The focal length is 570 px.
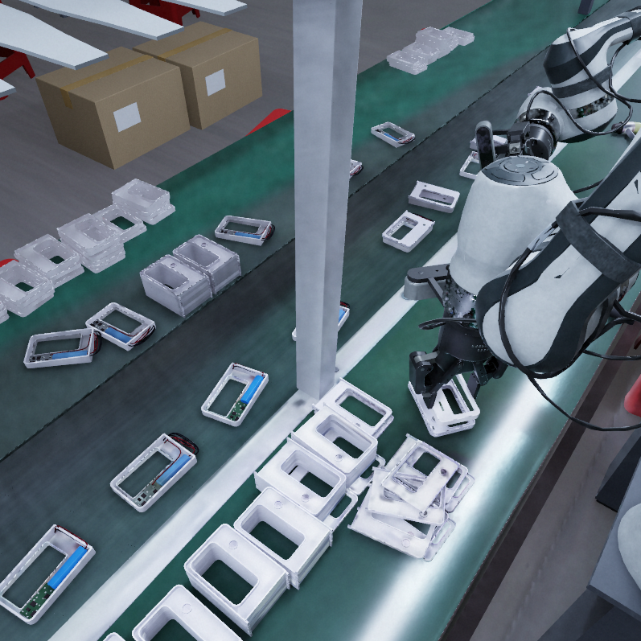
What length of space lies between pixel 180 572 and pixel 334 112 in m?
0.535

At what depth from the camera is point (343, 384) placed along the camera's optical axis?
0.851 meters

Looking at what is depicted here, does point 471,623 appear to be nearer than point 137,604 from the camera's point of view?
No

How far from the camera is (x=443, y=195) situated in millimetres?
1230

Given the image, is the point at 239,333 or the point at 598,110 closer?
the point at 239,333

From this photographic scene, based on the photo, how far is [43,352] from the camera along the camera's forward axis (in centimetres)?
91.6

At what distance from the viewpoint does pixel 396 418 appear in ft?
2.694

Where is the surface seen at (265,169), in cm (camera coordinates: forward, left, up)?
(131.7, 12.2, 34.1)

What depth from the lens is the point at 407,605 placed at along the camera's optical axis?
2.076ft

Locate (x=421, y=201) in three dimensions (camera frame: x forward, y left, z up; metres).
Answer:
(1.216, -0.215, 0.252)

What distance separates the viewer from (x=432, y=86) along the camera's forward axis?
1.650 metres

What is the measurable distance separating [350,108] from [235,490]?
484 millimetres

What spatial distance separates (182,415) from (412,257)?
0.531 meters

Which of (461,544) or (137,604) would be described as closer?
(137,604)

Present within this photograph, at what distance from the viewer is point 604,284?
415 mm

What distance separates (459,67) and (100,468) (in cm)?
154.9

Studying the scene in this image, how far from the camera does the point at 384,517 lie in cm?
70.2
